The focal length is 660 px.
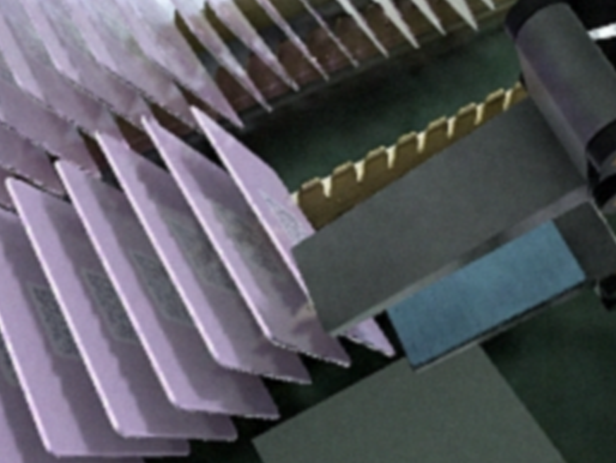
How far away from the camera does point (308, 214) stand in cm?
24.7

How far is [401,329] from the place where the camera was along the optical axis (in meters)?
0.212

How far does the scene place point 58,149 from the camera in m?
0.235

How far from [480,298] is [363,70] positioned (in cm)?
16.3

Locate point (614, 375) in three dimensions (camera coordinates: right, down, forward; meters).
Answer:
(0.115, 0.055, 0.237)

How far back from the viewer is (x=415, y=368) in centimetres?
20.9

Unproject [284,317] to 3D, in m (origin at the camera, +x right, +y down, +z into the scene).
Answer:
(-0.006, 0.024, 0.180)

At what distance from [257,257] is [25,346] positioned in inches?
2.67

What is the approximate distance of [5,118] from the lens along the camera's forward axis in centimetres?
21.6

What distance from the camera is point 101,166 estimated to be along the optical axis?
275 millimetres

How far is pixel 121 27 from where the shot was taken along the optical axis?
27.1cm

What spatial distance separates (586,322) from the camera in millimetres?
250

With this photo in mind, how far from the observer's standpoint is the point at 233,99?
0.286 metres

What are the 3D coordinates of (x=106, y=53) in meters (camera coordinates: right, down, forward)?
(-0.066, -0.057, 0.229)
